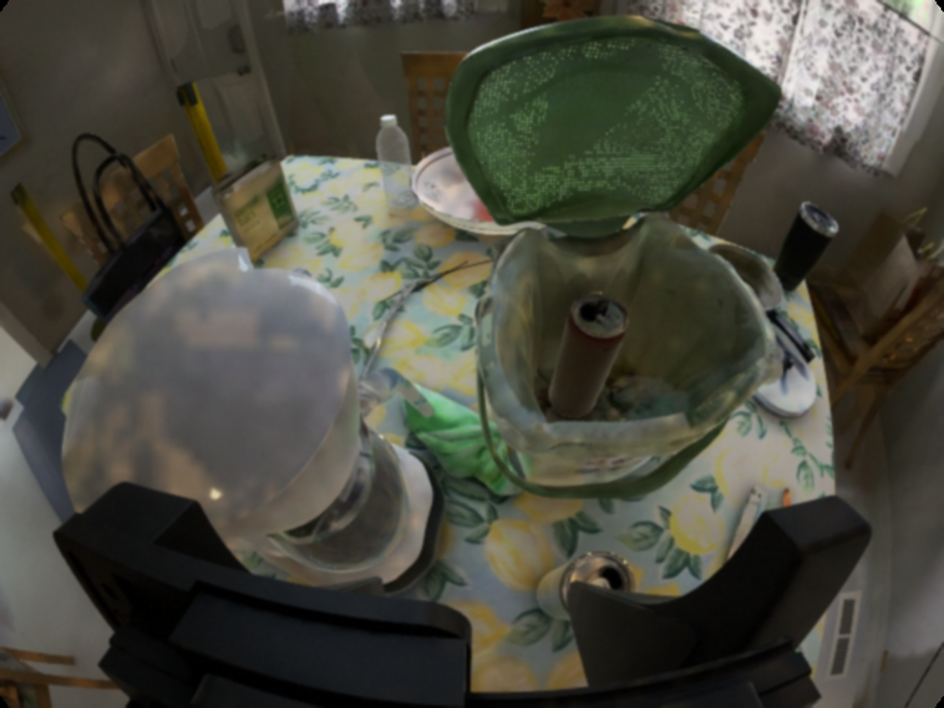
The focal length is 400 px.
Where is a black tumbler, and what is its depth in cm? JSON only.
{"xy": [811, 229], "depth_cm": 50.7}
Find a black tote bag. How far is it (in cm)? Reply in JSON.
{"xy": [146, 239], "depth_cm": 75.2}
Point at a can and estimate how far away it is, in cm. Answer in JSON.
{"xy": [578, 373], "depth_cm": 38.0}
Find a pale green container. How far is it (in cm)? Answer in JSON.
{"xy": [654, 394], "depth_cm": 47.6}
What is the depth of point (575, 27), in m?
0.163
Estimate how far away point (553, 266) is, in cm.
36.3
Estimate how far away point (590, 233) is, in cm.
35.7
